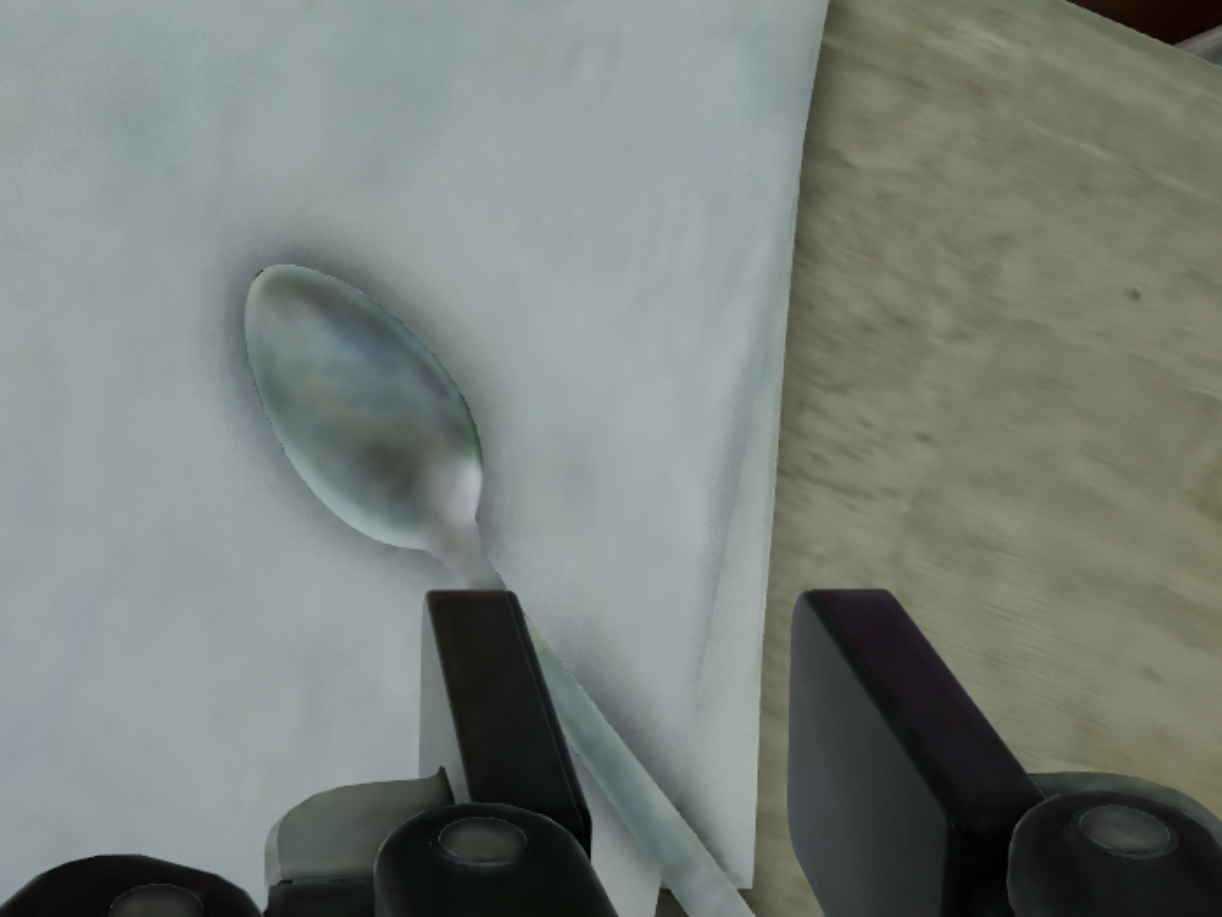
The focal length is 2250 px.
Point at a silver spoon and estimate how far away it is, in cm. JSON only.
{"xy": [351, 391], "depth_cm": 34.1}
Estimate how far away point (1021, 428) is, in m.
0.356
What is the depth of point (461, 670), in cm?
15.1
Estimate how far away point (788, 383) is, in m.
0.351
